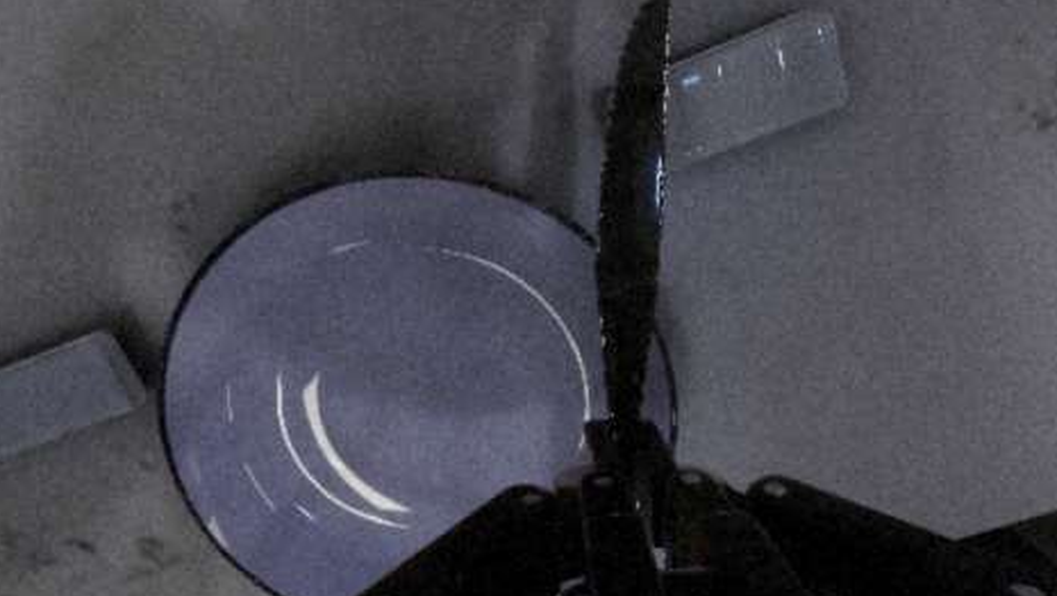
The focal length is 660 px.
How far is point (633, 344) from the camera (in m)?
0.19
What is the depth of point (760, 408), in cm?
26.6
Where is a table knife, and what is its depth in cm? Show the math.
Position in the image: (623, 294)
Opposite edges: (596, 232), (661, 236)
Size in the image = √((661 - 596)² + (236 - 232)²) = 65 px
Actual size ≈ 1.7 cm
Depth = focal length · actual size / size in the image = 660 · 1.7 / 65 = 17.3 cm
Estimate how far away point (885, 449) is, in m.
0.27
